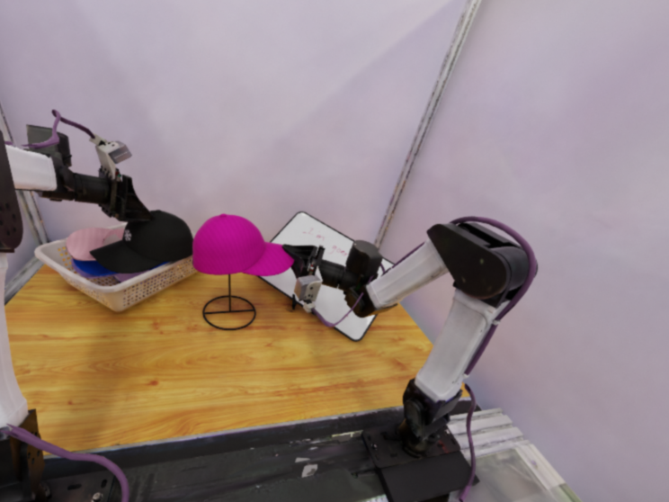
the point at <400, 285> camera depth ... 49.4 centimetres
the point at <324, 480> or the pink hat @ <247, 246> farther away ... the pink hat @ <247, 246>
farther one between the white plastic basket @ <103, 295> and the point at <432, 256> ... the white plastic basket @ <103, 295>
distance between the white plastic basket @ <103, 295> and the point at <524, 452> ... 100.7 centimetres
